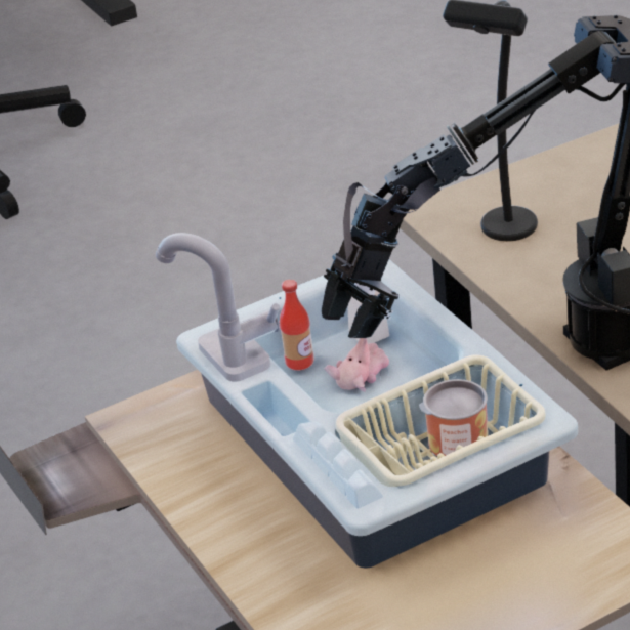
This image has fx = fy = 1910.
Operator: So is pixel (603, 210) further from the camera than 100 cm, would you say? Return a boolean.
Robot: True
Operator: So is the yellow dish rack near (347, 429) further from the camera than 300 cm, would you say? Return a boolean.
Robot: False
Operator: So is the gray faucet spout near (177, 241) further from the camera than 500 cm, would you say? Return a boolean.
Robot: False
